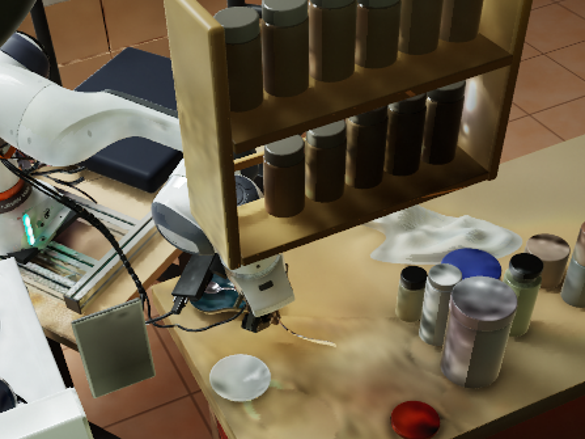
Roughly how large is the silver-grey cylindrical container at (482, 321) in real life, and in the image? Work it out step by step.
Physical size ≈ 17.7 cm
Endpoints: (460, 386), (490, 278)
Apparent size = √((490 − 460)² + (386 − 278)²) = 112 px
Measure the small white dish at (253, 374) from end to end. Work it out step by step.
Physical size ≈ 9.8 cm
Endpoints: (209, 377), (270, 377)
Apparent size = 270 − 209 = 61 px
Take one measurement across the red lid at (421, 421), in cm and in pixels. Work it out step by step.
Physical size ≈ 7.6 cm
Endpoints: (390, 421), (441, 421)
Apparent size = 441 − 390 = 51 px
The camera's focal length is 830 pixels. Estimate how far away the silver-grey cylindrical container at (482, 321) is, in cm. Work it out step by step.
Depth = focal length × physical size ÷ apparent size = 830 × 17.7 ÷ 112 = 131.2 cm
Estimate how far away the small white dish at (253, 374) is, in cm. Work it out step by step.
Depth = focal length × physical size ÷ apparent size = 830 × 9.8 ÷ 61 = 133.3 cm
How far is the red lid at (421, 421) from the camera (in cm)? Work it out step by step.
Depth = focal length × physical size ÷ apparent size = 830 × 7.6 ÷ 51 = 123.7 cm
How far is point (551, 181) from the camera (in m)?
1.644
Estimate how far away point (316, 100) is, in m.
0.763
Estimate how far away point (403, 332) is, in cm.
139.8
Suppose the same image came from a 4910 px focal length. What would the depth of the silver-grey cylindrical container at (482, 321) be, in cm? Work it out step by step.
Depth = focal length × physical size ÷ apparent size = 4910 × 17.7 ÷ 112 = 776.0 cm
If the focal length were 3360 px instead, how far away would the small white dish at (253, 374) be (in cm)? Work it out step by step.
Depth = focal length × physical size ÷ apparent size = 3360 × 9.8 ÷ 61 = 539.8 cm
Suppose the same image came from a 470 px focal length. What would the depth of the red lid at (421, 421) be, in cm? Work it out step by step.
Depth = focal length × physical size ÷ apparent size = 470 × 7.6 ÷ 51 = 70.0 cm
